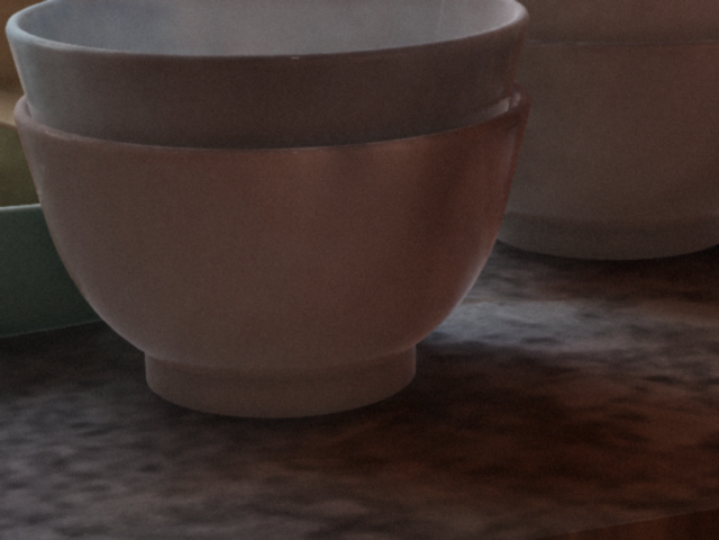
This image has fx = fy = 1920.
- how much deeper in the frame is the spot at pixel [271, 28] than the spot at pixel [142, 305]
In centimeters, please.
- ~7.0 cm.
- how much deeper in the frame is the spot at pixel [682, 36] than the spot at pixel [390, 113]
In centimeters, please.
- ~9.8 cm.
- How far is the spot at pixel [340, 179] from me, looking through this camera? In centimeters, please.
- ~34.7 cm.
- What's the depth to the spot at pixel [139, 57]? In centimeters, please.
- ~34.3 cm.
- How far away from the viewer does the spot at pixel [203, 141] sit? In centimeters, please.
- ~34.7 cm.
